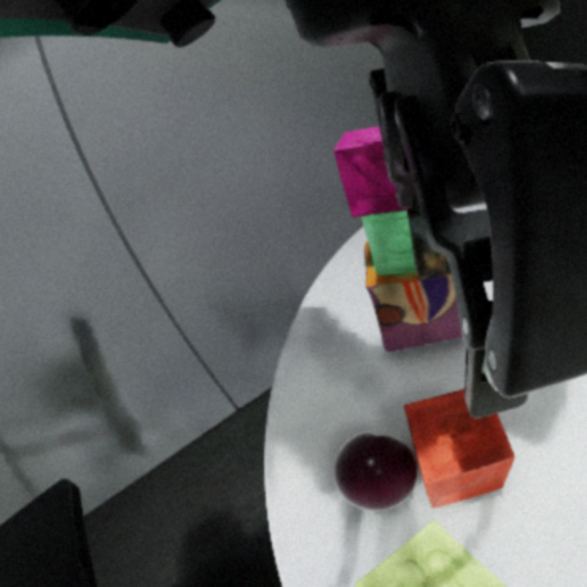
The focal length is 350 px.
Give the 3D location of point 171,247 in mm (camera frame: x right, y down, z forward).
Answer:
(-339, -128, 936)

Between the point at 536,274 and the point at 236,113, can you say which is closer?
the point at 536,274

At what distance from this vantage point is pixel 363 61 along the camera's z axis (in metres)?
0.952

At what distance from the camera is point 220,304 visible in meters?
1.078

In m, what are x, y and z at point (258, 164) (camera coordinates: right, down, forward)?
(-0.107, -0.363, 0.960)

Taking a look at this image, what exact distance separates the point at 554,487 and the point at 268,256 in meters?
0.996

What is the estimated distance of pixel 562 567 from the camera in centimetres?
11.9

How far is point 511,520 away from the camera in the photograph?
15.8 cm

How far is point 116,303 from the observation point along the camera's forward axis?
91.3 cm

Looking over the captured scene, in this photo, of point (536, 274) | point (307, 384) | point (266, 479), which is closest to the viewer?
point (536, 274)

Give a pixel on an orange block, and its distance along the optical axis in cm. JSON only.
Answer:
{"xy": [468, 471], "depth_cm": 15.4}

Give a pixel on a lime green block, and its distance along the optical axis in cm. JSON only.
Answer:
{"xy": [439, 575], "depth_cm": 11.8}

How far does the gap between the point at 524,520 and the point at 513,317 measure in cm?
20.6

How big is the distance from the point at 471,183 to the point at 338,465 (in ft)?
0.598

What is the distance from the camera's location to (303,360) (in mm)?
339

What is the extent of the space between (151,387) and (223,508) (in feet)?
1.464

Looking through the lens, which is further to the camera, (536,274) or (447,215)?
(447,215)

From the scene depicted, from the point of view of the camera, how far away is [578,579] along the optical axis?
107 mm

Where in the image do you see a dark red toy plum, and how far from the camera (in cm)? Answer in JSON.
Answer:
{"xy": [357, 468], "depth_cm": 18.5}

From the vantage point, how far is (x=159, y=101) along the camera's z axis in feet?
2.505
